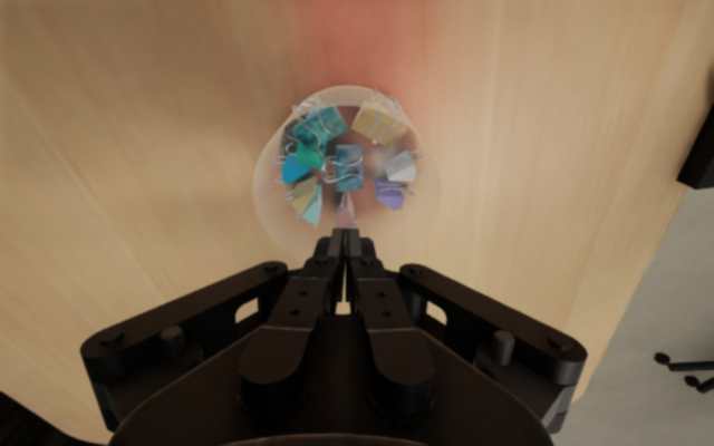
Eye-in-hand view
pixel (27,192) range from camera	21.4 cm.
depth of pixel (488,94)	18.2 cm.
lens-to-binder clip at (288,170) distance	17.8 cm.
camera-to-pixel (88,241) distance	23.8 cm.
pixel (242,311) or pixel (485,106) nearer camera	Pixel (485,106).
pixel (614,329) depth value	30.7 cm.
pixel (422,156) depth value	18.2 cm.
